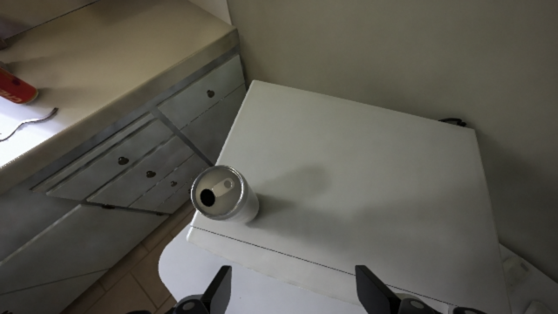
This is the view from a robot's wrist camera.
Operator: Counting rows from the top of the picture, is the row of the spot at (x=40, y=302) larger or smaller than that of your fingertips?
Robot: larger
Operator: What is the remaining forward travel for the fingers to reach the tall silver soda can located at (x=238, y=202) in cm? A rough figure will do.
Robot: 4 cm
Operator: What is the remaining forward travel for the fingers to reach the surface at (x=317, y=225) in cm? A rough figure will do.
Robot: 17 cm
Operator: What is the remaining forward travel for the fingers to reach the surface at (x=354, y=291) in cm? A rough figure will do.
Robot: 15 cm
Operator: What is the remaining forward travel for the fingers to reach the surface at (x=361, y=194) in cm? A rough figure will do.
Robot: 19 cm
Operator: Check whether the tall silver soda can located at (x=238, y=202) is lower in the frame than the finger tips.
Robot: no
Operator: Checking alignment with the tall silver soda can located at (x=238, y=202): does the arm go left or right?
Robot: left
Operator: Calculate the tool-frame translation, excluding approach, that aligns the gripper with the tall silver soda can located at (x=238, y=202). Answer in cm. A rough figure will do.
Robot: 5 cm to the left and 5 cm up
